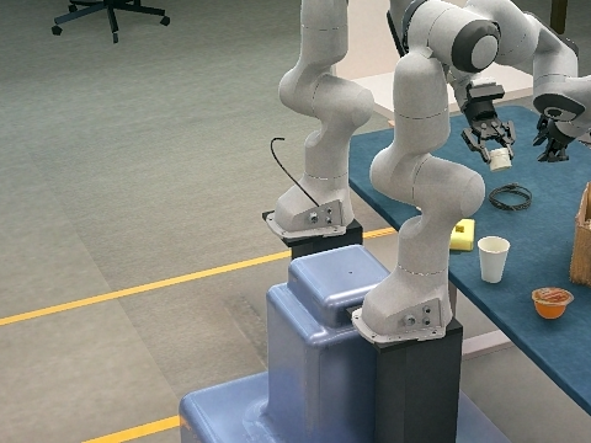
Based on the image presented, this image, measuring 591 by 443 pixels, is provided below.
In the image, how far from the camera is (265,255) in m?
4.405

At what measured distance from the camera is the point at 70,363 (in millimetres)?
3820

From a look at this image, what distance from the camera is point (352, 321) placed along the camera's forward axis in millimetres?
2633

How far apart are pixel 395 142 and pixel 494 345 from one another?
157.1 centimetres

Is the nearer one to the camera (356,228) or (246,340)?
(356,228)

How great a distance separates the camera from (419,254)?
2520 millimetres

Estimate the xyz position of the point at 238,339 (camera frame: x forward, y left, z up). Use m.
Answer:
(3.928, 0.188, -0.385)

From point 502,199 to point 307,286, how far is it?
2.247 ft

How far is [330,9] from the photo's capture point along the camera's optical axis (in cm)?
273.8

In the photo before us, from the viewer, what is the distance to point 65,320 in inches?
159.03

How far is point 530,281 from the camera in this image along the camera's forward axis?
2.793 metres

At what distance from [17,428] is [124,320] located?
0.622m

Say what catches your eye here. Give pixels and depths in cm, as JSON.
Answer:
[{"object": "white paper cup", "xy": [498, 246], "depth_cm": 279.7}, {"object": "black cable", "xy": [520, 206], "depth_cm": 309.3}, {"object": "orange jelly cup", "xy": [548, 303], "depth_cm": 260.1}]

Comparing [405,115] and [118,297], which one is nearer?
[405,115]

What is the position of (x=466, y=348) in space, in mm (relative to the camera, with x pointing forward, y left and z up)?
(3808, -543, -406)

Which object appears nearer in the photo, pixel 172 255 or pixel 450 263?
pixel 450 263

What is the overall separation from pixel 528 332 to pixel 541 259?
0.327 m

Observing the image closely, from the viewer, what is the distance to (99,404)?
3632mm
